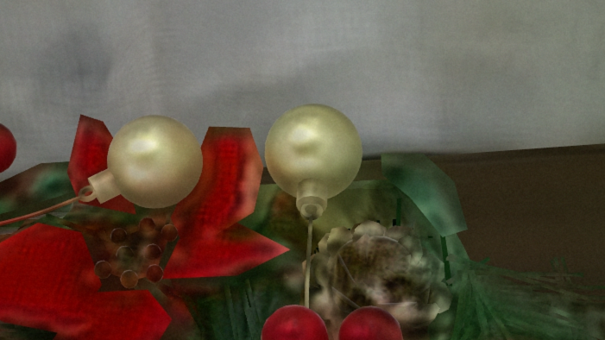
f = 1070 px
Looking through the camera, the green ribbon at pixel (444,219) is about 0.250m away.
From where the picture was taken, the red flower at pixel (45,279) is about 0.247m away.
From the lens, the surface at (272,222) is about 0.270m away.
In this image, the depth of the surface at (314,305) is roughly 0.255m.
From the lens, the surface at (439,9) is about 0.382m away.
